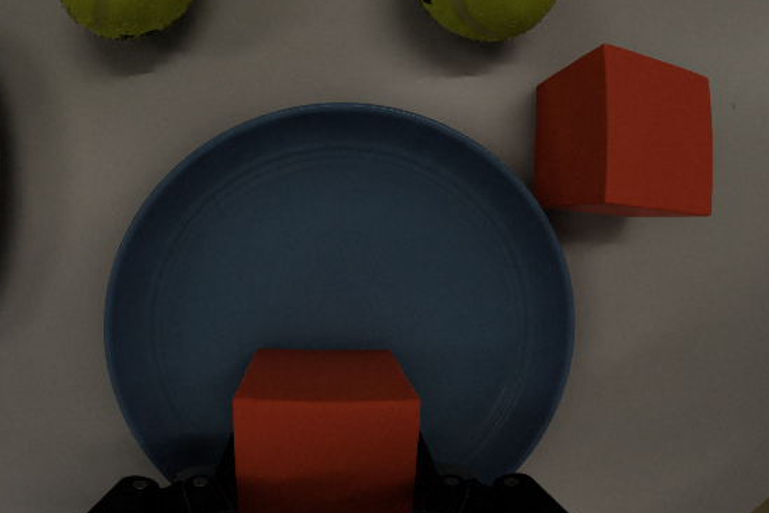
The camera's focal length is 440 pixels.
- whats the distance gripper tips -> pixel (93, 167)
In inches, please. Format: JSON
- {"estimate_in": 6.6}
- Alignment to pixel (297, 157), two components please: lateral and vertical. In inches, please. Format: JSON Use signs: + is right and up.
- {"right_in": -0.5, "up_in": 4.8}
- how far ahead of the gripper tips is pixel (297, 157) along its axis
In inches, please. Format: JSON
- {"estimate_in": 0.6}
